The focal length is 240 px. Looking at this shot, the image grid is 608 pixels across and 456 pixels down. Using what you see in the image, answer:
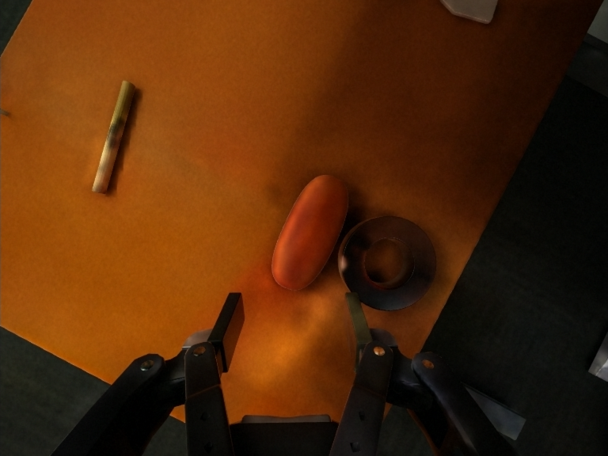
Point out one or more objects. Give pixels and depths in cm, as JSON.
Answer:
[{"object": "thin cylindrical stick", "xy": [99, 181], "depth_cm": 17.8}, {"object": "reddish-orange oval capsule", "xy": [299, 238], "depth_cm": 16.4}]

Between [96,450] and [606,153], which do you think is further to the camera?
[606,153]

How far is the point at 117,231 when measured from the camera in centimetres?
18.5

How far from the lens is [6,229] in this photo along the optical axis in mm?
185

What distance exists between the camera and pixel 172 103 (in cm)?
18.7

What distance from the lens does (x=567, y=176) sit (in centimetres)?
73.8

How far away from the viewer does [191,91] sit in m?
0.187

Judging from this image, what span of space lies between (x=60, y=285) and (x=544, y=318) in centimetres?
108.4

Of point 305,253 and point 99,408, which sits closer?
point 99,408

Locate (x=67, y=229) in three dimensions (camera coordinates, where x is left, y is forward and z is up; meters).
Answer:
(0.180, 0.185, -0.002)

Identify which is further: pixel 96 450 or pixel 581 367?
pixel 581 367

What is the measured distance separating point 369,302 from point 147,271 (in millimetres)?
166

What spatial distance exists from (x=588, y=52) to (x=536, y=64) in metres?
0.840

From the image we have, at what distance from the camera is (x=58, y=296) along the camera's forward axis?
0.604 ft

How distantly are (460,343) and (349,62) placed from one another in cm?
83.8

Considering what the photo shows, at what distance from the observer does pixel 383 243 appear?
0.187m

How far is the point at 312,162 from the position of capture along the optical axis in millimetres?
187

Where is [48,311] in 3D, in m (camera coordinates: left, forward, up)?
(0.193, 0.184, -0.063)
